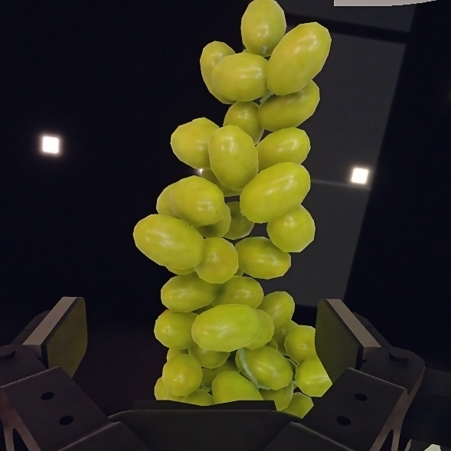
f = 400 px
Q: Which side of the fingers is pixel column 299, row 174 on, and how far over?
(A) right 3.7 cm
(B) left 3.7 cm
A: A
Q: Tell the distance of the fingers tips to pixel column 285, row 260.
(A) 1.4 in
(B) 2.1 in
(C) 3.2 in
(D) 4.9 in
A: B
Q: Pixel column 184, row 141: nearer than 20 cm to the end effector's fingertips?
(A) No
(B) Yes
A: B
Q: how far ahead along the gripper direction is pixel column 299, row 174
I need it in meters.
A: 0.012 m
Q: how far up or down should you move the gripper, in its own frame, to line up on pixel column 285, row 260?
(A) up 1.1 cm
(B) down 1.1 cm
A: A
